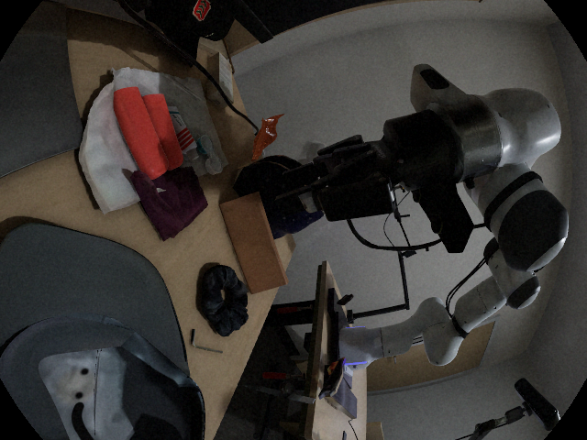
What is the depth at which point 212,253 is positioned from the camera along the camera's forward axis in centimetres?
31.1

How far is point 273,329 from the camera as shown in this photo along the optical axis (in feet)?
6.245

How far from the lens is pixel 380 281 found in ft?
4.977

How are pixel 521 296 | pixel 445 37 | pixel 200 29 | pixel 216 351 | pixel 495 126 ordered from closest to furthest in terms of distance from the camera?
pixel 495 126, pixel 216 351, pixel 200 29, pixel 521 296, pixel 445 37

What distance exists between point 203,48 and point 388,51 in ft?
3.558

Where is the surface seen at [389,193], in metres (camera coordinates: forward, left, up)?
(0.158, -0.070, 0.019)

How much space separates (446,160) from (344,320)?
87.7 cm

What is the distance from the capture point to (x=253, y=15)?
144 millimetres

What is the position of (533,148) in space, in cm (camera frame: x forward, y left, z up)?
(13.3, -24.5, 7.3)

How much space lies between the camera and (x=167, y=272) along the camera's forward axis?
22.6cm

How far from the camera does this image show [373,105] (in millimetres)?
1106

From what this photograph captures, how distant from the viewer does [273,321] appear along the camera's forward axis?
2.807ft

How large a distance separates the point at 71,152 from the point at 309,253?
147.0 cm

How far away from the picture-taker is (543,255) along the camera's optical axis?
0.426 ft

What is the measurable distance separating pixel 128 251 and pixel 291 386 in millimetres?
583

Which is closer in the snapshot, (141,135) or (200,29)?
(141,135)

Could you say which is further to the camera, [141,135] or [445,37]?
[445,37]
